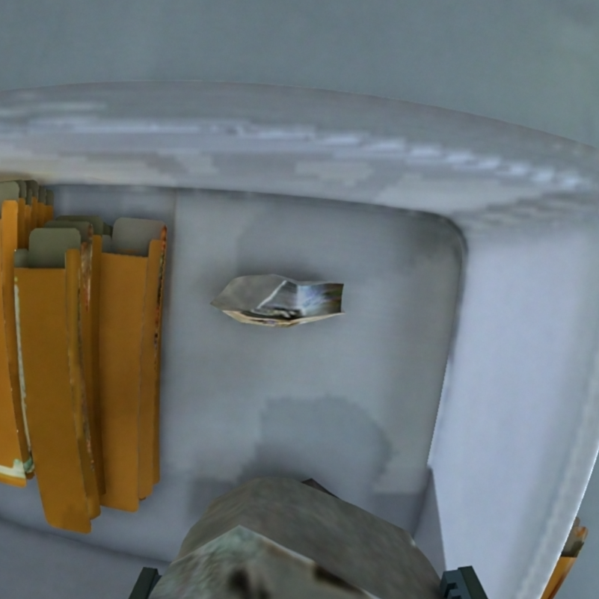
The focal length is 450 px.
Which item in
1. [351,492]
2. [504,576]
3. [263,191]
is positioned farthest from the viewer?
[351,492]

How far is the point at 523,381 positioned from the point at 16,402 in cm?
20.8

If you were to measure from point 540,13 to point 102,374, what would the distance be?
11.28 inches

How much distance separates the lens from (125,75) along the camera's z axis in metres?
0.187

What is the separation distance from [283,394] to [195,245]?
7.8cm

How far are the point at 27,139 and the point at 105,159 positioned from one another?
0.032m

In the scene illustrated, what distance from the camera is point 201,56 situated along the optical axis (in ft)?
0.612

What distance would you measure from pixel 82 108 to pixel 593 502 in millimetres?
320

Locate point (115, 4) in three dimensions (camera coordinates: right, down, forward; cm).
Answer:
(-9.4, -15.3, 18.2)

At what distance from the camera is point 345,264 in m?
0.195

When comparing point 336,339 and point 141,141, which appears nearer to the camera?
point 141,141

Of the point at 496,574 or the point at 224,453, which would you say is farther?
the point at 224,453

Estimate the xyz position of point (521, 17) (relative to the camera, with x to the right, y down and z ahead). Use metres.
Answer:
(0.116, -0.149, 0.182)

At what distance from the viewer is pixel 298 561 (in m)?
0.071

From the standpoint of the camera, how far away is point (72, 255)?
6.33 inches

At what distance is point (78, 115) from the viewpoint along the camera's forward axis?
0.330 ft

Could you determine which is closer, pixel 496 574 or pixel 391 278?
pixel 496 574

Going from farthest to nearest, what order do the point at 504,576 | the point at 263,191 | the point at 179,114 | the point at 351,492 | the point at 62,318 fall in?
the point at 351,492, the point at 263,191, the point at 62,318, the point at 504,576, the point at 179,114

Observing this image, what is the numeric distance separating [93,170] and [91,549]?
0.206m

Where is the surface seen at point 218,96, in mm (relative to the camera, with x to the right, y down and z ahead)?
(-20, -49, 100)

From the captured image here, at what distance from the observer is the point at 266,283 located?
160 mm

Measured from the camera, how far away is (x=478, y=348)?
0.178 meters

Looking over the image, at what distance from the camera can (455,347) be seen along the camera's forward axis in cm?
19.9
